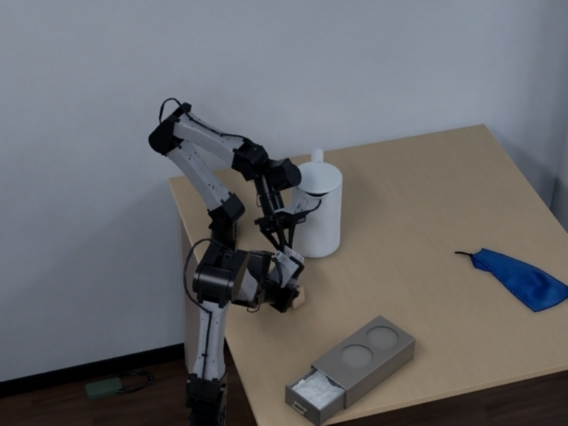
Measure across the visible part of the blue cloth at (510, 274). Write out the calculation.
Real span: about 26.5 cm
Opposite edges: (476, 253), (559, 303)
Apparent span = sqrt((559 - 476)^2 + (303 - 253)^2) = 97 px
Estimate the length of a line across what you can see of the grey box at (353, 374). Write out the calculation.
Real span: about 13.5 cm
Opposite edges: (333, 347), (367, 393)
Apparent span = sqrt((367 - 333)^2 + (393 - 347)^2) = 57 px
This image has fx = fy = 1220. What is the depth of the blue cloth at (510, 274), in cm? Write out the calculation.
Depth = focal length * real span / apparent span = 1220 * 26.5 / 97 = 333.3 cm
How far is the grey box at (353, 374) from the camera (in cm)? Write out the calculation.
Depth = focal length * real span / apparent span = 1220 * 13.5 / 57 = 288.9 cm
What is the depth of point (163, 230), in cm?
369.2
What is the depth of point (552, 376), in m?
3.997
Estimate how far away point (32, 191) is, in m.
3.456
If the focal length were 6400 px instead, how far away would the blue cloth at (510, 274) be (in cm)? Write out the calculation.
Depth = focal length * real span / apparent span = 6400 * 26.5 / 97 = 1748.5 cm
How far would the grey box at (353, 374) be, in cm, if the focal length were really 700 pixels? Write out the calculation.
Depth = focal length * real span / apparent span = 700 * 13.5 / 57 = 165.8 cm
